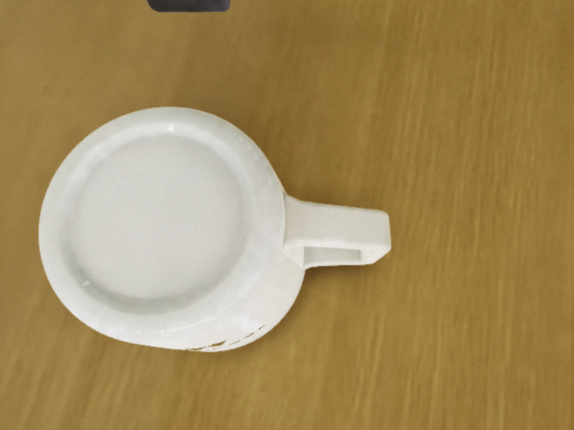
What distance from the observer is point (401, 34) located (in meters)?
0.230

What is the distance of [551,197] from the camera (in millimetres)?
204

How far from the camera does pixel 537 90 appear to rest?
22.0 cm

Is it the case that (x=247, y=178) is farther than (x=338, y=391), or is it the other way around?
(x=338, y=391)

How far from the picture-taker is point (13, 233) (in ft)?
0.667

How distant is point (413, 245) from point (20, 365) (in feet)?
0.677

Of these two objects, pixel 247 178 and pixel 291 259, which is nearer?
pixel 247 178

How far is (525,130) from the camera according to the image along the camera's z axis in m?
0.214

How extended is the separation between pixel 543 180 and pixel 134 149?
0.207 m

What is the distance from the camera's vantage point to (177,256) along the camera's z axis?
0.366 feet

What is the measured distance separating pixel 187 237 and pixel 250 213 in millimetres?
20

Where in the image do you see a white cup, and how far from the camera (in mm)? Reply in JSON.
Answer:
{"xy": [158, 220], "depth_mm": 114}

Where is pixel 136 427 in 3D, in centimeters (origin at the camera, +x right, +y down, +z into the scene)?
(-7.1, 10.1, 17.9)

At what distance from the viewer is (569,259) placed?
196 millimetres

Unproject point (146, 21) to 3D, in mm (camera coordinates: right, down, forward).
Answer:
(-87, -120, 235)

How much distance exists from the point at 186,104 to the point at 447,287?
0.577ft

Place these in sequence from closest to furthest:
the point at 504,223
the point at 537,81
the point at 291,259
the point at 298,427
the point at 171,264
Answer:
the point at 171,264 < the point at 291,259 < the point at 298,427 < the point at 504,223 < the point at 537,81

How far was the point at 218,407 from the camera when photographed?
0.593 ft
